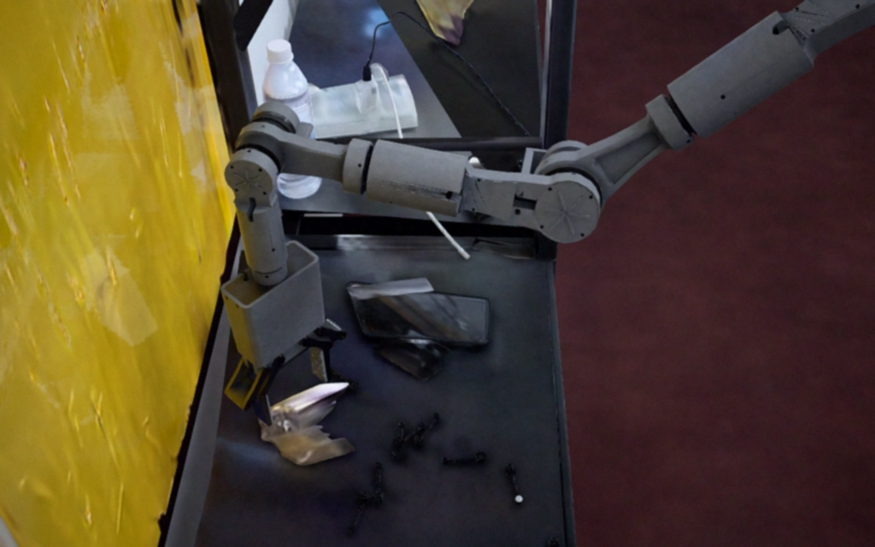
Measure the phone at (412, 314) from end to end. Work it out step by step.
Physical span ≈ 17.2 cm
Edges: (354, 310), (490, 321)
Apparent span = sqrt((490 - 354)^2 + (321 - 310)^2) = 136 px
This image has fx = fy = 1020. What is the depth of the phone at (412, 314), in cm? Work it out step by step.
Distance = focal length * physical span / apparent span = 1020 * 17.2 / 136 = 129.0 cm
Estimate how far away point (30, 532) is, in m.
0.783
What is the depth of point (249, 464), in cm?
114.5
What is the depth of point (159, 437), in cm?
110.0
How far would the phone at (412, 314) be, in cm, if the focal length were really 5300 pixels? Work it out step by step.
Distance = focal length * physical span / apparent span = 5300 * 17.2 / 136 = 670.3 cm
